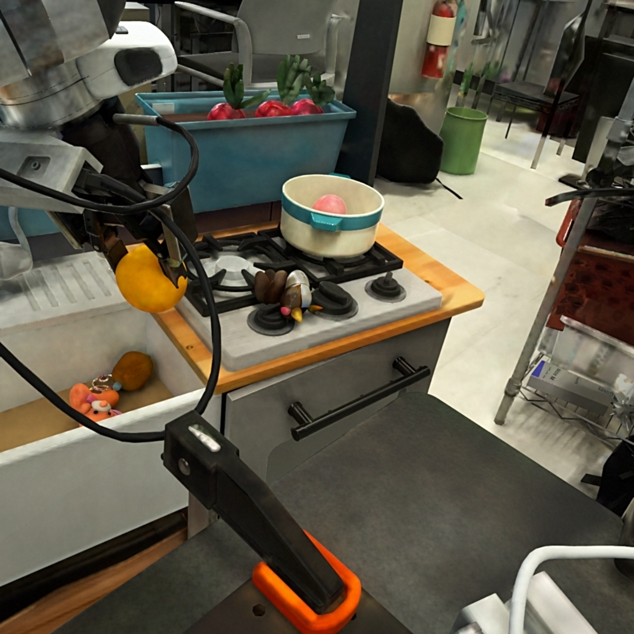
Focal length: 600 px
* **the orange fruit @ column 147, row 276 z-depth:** 52.6 cm
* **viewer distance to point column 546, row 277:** 211.2 cm
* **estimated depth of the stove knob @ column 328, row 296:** 65.0 cm
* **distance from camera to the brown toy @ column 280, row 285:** 61.0 cm
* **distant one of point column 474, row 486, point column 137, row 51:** Point column 137, row 51
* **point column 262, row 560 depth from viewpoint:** 26.1 cm
